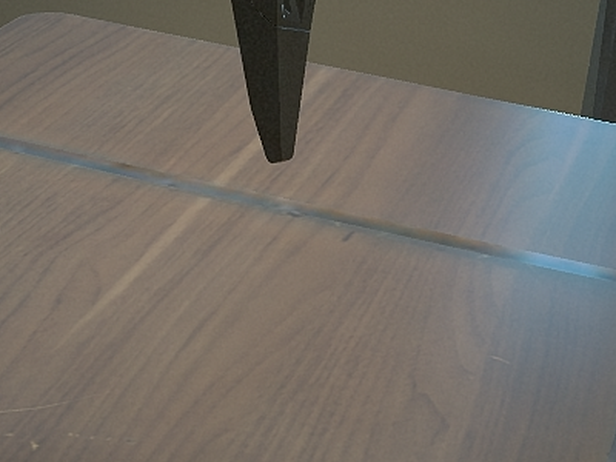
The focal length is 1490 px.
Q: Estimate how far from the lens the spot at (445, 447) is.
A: Depth: 61cm.
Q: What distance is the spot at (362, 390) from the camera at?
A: It's 64cm away.
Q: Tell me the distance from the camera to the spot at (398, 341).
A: The camera is 68cm from the spot at (398, 341).
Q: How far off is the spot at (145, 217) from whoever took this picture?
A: Maybe 77cm.
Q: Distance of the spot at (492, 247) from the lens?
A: Maybe 78cm.
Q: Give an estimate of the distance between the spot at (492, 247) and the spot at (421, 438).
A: About 18cm apart.
